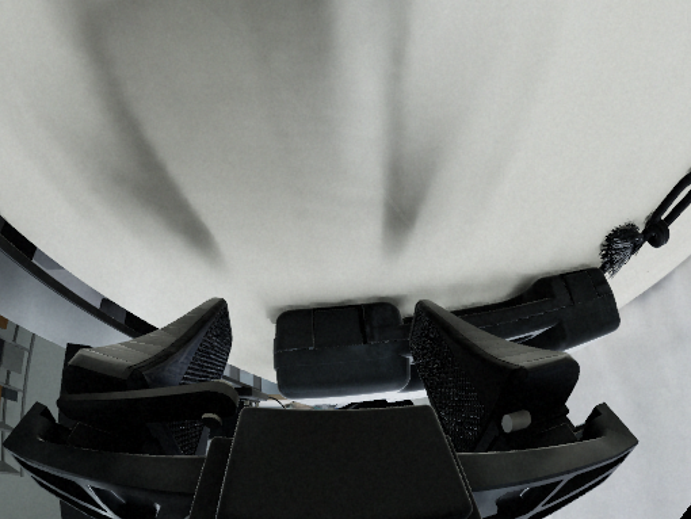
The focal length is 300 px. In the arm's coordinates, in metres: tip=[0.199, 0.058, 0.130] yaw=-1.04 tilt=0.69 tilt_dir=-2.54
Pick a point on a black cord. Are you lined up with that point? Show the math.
Black cord: pixel (652, 231)
Spot straight below the gripper: (317, 254)
Offset right in the image ≈ 0.227 m
Offset up in the image ≈ 0.031 m
Image right, in the arm's axes = (cos(yaw), sin(yaw)) = (cos(-1.04), sin(-1.04)) = (0.506, -0.862)
Image up, in the arm's axes = (-sin(yaw), cos(yaw)) = (0.862, 0.506)
Move = offset right * image right + offset up * image up = 0.227 * (0.506, -0.862) + 0.031 * (0.862, 0.506) = (0.142, -0.180) m
New position = tip + move = (0.199, 0.058) + (0.142, -0.180) = (0.341, -0.122) m
Distance to move = sqrt(0.142^2 + (-0.180)^2) = 0.229 m
Lined up (within 0.02 m)? 0.229 >= 0.02, so no
